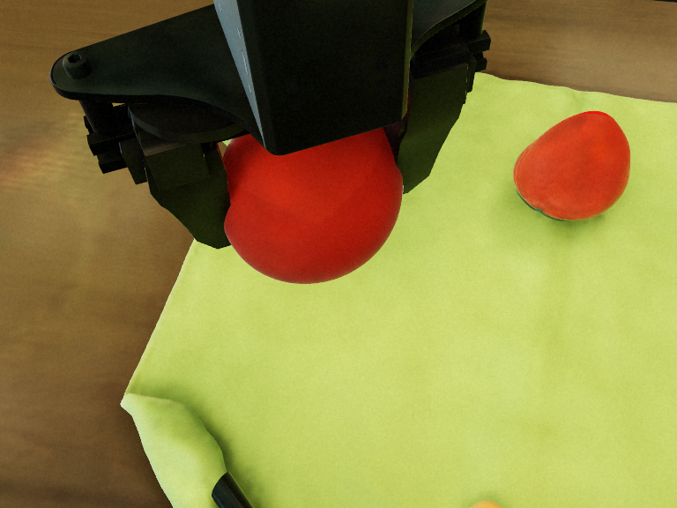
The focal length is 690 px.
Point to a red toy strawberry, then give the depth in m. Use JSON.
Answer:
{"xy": [562, 170], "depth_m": 0.257}

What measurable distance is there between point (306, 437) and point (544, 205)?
4.98 inches

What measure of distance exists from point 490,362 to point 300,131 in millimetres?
150

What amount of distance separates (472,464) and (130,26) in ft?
0.917

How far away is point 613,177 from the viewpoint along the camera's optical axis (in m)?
0.260

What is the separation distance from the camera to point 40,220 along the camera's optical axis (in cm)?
29.6

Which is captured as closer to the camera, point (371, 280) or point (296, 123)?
point (296, 123)

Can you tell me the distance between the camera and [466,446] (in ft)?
0.767

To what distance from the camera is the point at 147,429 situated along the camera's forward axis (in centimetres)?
22.7

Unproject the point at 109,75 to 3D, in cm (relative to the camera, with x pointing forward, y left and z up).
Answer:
(14.2, 4.7, 3.7)

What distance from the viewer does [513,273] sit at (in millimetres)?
270

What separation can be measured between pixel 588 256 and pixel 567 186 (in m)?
0.032

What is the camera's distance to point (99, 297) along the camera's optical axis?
274 mm

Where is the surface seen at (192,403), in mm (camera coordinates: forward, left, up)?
(246, 52, -53)

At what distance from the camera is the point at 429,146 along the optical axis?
0.183m

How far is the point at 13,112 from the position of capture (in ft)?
1.091

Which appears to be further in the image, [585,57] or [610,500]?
[585,57]

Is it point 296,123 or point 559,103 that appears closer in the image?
point 296,123
